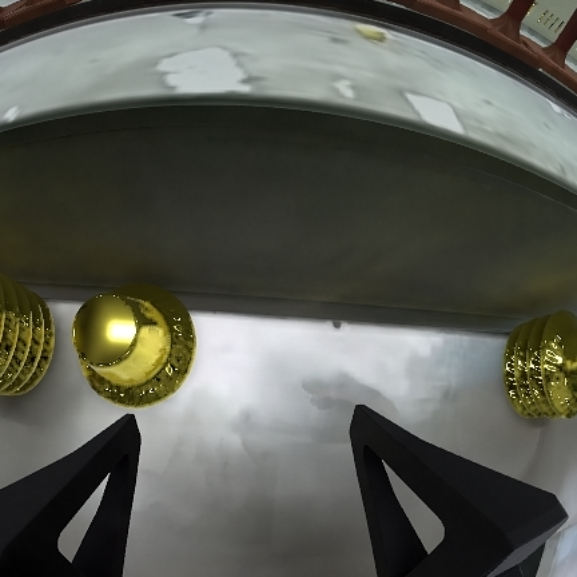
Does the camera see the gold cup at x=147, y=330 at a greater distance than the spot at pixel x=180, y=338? No
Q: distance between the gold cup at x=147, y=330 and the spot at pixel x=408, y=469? 6.9 inches
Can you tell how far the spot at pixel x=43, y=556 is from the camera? 1.3 inches
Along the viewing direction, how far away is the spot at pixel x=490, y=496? 1.8 inches
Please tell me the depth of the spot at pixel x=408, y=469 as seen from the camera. 2.7 inches
